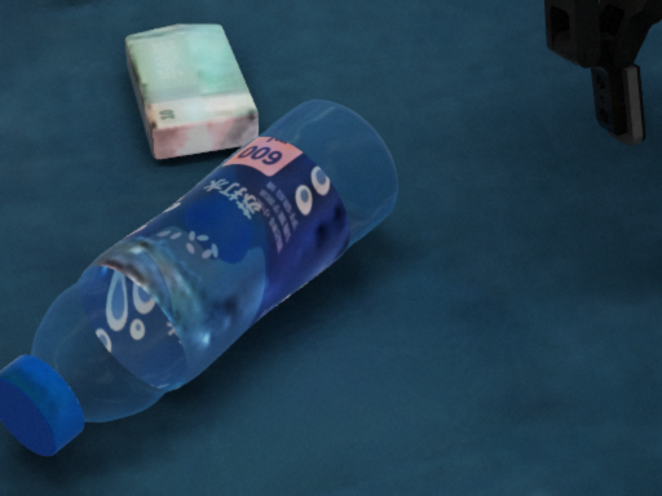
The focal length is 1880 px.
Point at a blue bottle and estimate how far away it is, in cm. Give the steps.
Position in the image: (30, 407)
Opposite edges: (5, 367), (67, 442)
Span in the image = √((67 - 5)² + (442 - 367)²) = 97 px
Physical span ≈ 4.0 cm
Distance = focal length · physical span / span in the image = 1880 · 4.0 / 97 = 77.5 cm
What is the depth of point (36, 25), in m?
1.02
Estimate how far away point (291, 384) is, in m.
0.84
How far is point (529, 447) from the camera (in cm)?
81.7
